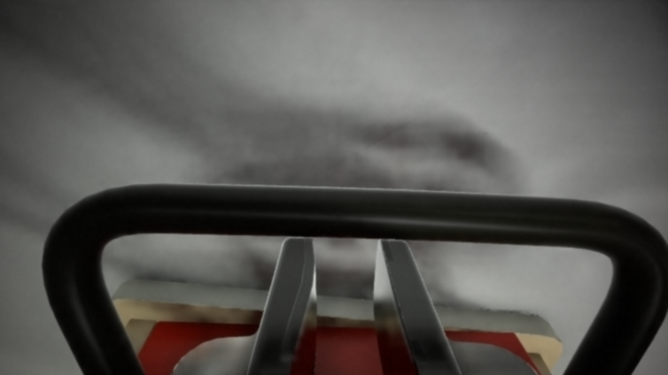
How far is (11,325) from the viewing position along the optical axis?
124 mm

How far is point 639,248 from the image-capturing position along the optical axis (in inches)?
2.08

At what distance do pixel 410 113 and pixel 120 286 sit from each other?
0.341ft

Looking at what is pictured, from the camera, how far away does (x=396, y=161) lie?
0.09m

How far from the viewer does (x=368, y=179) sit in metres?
0.10

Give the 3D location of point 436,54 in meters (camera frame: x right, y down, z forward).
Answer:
(0.024, -0.031, 0.080)

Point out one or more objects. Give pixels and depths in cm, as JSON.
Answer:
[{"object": "light wooden box", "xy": [147, 318], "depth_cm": 10.9}]

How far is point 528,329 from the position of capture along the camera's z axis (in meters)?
0.11

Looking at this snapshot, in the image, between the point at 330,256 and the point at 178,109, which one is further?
the point at 330,256

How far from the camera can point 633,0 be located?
2.96 inches

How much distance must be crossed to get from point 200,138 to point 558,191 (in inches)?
3.89

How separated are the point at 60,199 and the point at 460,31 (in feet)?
0.38

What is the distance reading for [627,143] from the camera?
0.299 feet

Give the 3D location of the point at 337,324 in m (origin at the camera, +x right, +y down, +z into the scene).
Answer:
(0.001, 0.043, 0.110)

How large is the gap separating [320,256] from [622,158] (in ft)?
0.29

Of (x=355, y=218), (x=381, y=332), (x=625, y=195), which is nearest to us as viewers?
(x=355, y=218)

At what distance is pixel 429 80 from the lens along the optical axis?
0.08 m

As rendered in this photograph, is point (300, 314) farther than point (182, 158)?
No
